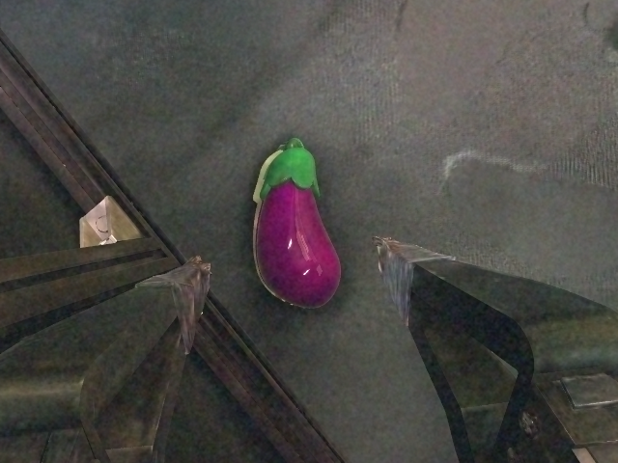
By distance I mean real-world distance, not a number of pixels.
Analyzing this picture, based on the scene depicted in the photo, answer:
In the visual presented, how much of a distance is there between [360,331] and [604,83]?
177 mm

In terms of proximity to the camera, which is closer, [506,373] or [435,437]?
[506,373]

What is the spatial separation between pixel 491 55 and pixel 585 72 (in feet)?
0.15

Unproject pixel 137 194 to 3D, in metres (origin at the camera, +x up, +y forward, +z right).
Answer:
(0.020, 0.232, -0.094)

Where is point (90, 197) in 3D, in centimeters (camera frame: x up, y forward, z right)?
(1.8, 21.6, -11.2)

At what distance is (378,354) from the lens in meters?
0.23

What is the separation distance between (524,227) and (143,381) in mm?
193

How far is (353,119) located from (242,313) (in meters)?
0.12

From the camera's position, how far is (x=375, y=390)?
0.749 ft

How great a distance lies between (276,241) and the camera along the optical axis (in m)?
0.19

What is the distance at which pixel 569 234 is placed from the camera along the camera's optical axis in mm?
217

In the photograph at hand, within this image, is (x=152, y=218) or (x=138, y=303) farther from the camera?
(x=152, y=218)

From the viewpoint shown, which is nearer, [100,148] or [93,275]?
[93,275]

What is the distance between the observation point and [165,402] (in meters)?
0.11

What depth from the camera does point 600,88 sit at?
0.21 metres

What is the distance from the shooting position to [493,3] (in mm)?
214

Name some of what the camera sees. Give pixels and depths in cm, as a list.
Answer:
- toy eggplant (287, 233): 19.3 cm

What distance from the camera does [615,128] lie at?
8.39 inches
